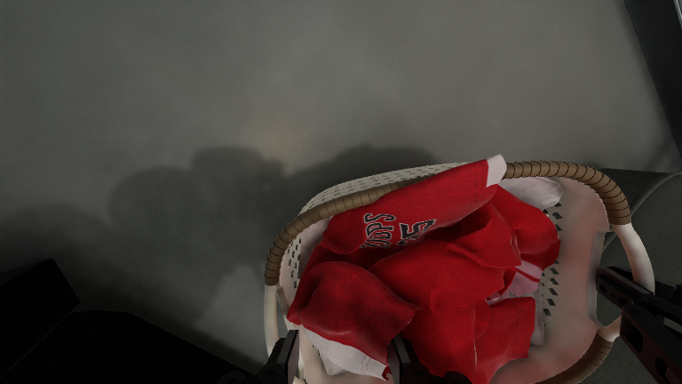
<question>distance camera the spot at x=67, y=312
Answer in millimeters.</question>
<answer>239 millimeters</answer>
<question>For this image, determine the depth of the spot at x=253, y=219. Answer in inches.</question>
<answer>12.7 inches</answer>
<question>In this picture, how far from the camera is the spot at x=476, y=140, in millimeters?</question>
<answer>403 millimeters</answer>
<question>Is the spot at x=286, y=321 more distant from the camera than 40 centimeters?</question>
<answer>no</answer>
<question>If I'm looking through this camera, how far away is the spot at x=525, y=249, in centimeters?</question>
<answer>23.8 centimeters</answer>
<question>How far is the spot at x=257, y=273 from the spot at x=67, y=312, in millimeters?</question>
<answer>175 millimeters</answer>
